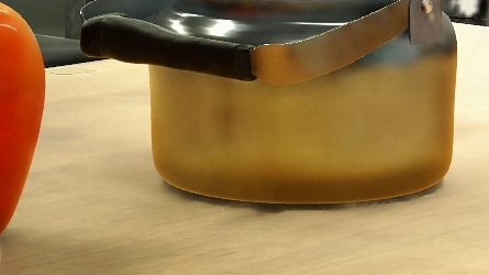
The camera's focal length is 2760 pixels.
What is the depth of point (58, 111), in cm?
117.1
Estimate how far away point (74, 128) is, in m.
1.13
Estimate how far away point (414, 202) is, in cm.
98.8
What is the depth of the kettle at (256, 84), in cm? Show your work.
Physical size ≈ 11.1 cm
Edge pixels: (149, 77), (454, 97)
Size in pixels = √((454 - 149)² + (97 - 77)²) = 306 px
Distance = focal length · physical size / size in pixels = 2760 · 11.1 / 306 = 100.1 cm
